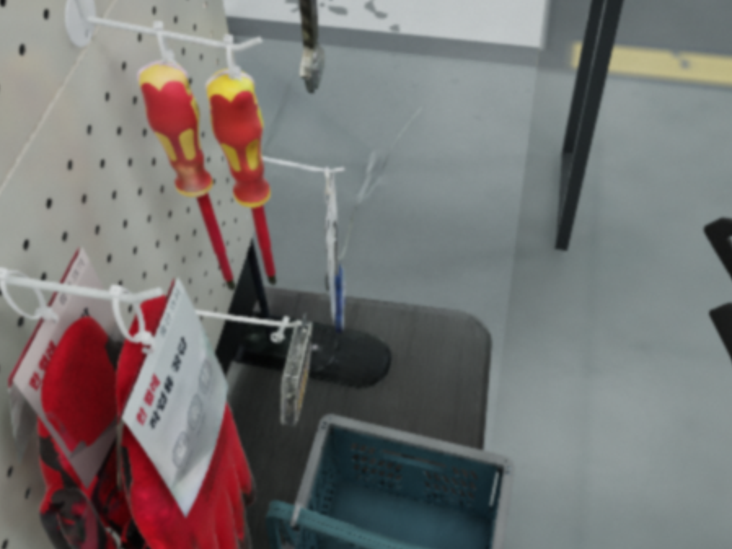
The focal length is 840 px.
Input: From the camera's point of view, is the flat package seen at (333, 261) or the small clear pack seen at (291, 386) farther away? Answer in JSON.
Output: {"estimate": "flat package"}
Input: Distance to point (463, 442) exceeds distance to point (731, 336) by how much? Report lengths in m. Answer in JSON.
Output: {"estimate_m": 0.546}
Input: How far from the adjustable wrench seen at (308, 35) is the flat package seen at (333, 261)? Report lengths in m. Answer in JSON.
Output: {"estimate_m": 0.310}
Input: Which is at less depth: the adjustable wrench seen at (308, 35) or point (248, 456)? Answer in JSON.
Output: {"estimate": "adjustable wrench seen at (308, 35)"}
Input: Is it point (35, 62) or point (419, 540) that's closer to the camera? Answer in JSON.
Output: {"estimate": "point (35, 62)"}
